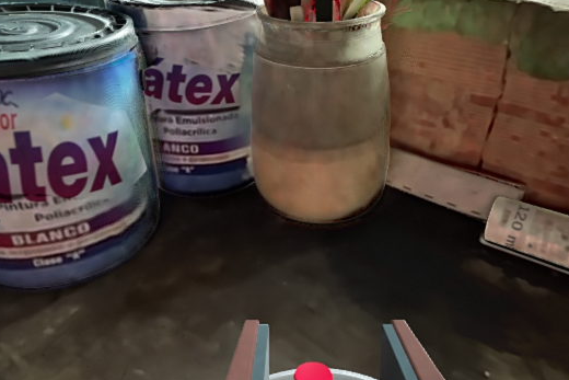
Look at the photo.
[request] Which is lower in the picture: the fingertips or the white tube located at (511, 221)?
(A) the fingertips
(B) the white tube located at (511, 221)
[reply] A
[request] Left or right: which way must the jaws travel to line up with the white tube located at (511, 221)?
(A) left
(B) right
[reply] B
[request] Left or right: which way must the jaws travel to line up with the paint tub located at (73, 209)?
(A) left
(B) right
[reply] A
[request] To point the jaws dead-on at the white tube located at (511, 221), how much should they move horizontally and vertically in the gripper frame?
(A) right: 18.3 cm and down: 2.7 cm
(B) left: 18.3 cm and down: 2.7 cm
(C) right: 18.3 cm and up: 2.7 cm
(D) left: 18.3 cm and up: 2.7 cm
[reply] A
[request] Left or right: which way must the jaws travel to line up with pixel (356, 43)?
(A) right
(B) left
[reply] A
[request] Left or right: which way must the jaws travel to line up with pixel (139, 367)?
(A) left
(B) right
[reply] A
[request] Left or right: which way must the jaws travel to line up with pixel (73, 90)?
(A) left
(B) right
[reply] A
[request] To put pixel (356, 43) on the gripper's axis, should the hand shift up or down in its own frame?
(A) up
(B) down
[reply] A
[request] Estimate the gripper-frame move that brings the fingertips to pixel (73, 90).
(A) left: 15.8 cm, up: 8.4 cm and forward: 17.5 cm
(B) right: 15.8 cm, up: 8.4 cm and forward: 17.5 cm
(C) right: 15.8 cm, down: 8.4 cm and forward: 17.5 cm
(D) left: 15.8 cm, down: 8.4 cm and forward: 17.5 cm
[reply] A
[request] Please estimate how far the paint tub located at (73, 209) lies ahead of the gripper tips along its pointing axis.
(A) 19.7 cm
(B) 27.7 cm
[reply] A
